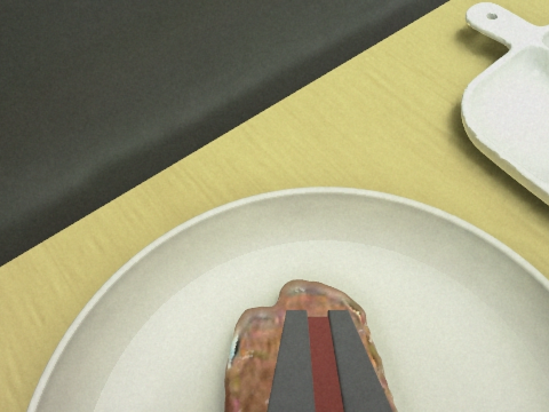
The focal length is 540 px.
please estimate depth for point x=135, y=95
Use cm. approximately 33.8 cm
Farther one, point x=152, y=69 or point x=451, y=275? point x=152, y=69
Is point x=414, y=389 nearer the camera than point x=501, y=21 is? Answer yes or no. yes
